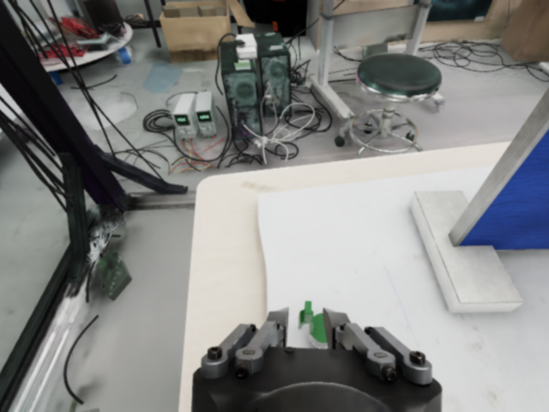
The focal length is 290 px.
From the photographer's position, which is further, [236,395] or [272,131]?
[272,131]

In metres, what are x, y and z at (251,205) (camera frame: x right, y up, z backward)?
(-0.032, 0.001, -0.411)

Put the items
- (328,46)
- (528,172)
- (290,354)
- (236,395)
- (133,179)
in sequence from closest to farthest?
(236,395)
(290,354)
(528,172)
(133,179)
(328,46)

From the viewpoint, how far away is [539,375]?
0.236 meters

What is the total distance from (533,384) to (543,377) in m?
0.013

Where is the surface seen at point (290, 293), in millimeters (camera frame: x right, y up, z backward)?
(17, -91, -302)

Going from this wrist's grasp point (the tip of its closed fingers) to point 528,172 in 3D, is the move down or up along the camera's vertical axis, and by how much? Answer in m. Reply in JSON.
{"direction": "up", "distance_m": 0.108}

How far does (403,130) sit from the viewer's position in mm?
1536

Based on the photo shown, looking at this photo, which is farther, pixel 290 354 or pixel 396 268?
pixel 396 268

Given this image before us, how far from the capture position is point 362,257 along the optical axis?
0.324 m

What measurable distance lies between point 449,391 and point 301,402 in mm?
236

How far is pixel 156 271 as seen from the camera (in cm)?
105.4

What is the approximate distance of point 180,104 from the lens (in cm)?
150.4

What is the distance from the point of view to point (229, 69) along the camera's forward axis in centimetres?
129.0

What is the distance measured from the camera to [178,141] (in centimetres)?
156.6

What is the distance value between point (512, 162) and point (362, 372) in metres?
0.205

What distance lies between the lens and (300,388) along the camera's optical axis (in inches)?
3.21

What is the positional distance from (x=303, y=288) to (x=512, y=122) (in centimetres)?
187.3

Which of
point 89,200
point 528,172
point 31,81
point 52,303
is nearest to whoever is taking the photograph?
point 528,172

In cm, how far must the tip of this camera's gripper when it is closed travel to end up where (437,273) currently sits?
16.7

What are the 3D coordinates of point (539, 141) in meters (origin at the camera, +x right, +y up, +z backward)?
(0.186, 0.046, -0.192)

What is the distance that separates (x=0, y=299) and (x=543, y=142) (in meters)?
1.427

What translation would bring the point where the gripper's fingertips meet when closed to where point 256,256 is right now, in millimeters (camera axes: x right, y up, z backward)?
(-47, 20, -133)

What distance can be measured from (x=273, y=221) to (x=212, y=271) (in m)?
0.094

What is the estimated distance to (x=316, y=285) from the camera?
30.5 centimetres

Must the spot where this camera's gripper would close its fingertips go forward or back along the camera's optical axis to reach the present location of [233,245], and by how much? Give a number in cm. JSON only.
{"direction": "forward", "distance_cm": 14.5}
